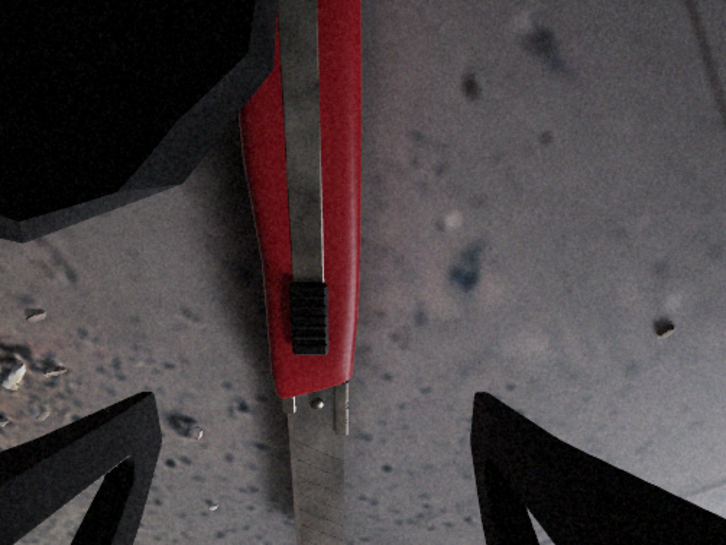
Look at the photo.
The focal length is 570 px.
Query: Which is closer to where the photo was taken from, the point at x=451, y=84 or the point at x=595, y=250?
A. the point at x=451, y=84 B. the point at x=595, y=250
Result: A
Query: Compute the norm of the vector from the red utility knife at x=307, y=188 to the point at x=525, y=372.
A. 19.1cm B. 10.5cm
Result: B
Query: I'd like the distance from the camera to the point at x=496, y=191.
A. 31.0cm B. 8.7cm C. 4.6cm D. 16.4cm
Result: D
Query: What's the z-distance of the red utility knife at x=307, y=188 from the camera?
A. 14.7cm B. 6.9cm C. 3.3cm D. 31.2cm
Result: A
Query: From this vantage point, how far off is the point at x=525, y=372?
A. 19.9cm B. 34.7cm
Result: A
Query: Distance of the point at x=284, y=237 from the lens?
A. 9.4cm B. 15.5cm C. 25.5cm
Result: B
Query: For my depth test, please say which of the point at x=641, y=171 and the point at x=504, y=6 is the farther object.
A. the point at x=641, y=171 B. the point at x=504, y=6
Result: A
